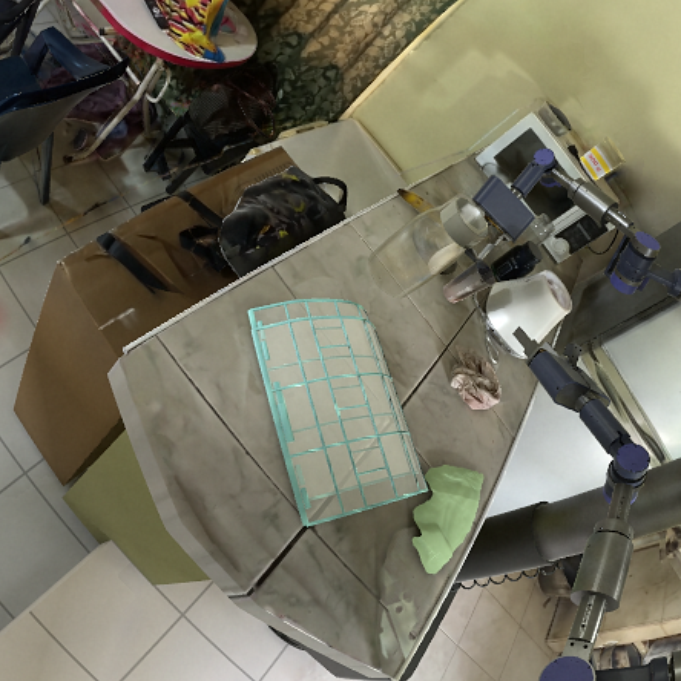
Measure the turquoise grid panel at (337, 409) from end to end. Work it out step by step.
True size ≈ 30.1 cm
Edges: (311, 317), (366, 510)
Size in the image = sqrt((366 - 311)^2 + (510 - 317)^2) = 201 px
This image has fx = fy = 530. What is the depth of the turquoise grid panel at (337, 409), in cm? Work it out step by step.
Depth = focal length * true size / size in the image = 530 * 30.1 / 201 = 79.4 cm
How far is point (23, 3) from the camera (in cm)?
156.9
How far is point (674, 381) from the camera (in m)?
1.325
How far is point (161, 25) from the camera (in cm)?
169.2
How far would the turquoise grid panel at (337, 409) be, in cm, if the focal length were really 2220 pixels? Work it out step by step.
Depth = focal length * true size / size in the image = 2220 * 30.1 / 201 = 332.4 cm
